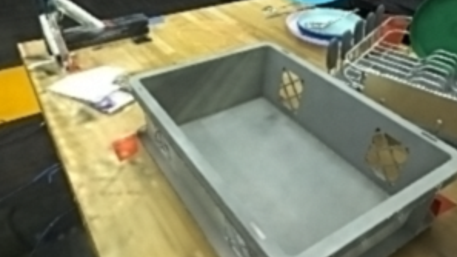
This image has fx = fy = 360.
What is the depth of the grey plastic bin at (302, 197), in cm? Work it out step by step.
True span ≈ 31.0 cm
Edge pixels: (190, 215), (364, 95)
Apparent span = √((364 − 190)² + (215 − 95)²) = 211 px
Depth = focal length × true span ÷ apparent span = 360 × 31.0 ÷ 211 = 52.9 cm
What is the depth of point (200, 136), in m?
0.650
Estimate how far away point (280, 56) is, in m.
0.675
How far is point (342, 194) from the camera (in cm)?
54.6
